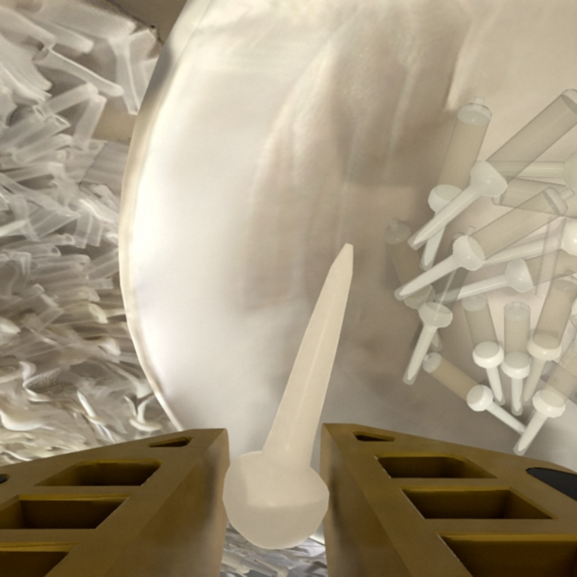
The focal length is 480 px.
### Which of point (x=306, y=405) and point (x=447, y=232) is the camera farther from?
point (x=447, y=232)

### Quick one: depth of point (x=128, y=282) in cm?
approx. 19.4 cm

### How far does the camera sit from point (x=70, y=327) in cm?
approx. 34.6 cm

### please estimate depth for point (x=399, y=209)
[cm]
approx. 24.6 cm

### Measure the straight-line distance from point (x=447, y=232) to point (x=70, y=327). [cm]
approx. 26.3 cm

